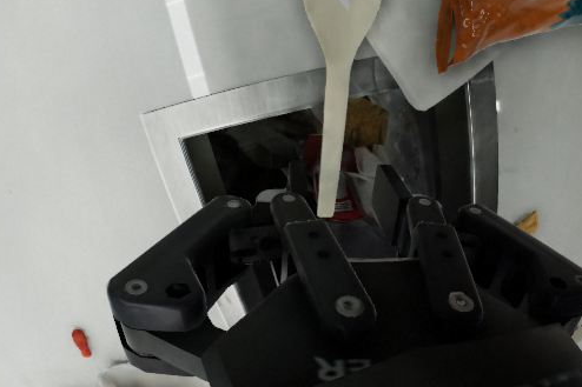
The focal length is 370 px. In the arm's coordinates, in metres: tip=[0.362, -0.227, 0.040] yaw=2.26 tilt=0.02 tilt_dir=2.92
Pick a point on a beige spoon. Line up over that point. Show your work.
Beige spoon: at (319, 4)
Spot straight below the gripper: (331, 163)
Gap right in the image ~ -0.013 m
Gap up in the image ~ 0.080 m
Image right, in the arm's axes = (cos(yaw), sin(yaw)) = (cos(2.26), sin(2.26)) = (-0.636, 0.772)
Image up, in the arm's axes = (-sin(yaw), cos(yaw)) = (-0.772, -0.636)
Move = gap right * image right + gap up * image up = -0.013 * (-0.636, 0.772) + 0.080 * (-0.772, -0.636) = (-0.053, -0.061) m
Target = tip + move = (0.362, -0.227) + (-0.053, -0.061) = (0.309, -0.288) m
Distance to move = sqrt((-0.053)**2 + (-0.061)**2) = 0.081 m
Lined up before moving (within 0.02 m)? 0.081 >= 0.02, so no
